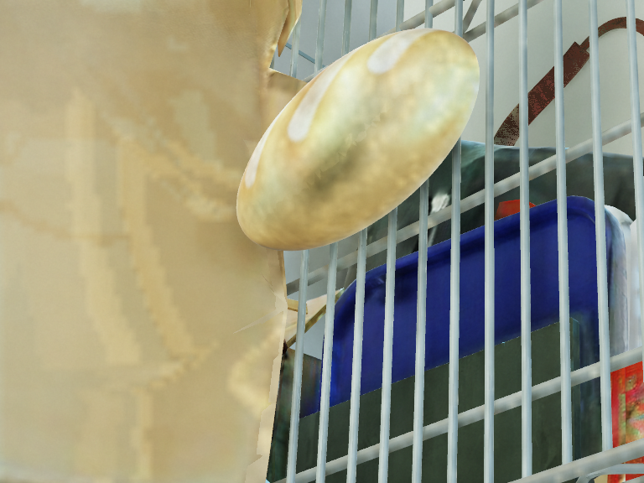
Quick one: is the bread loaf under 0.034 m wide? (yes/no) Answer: no
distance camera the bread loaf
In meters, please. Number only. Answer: 0.758
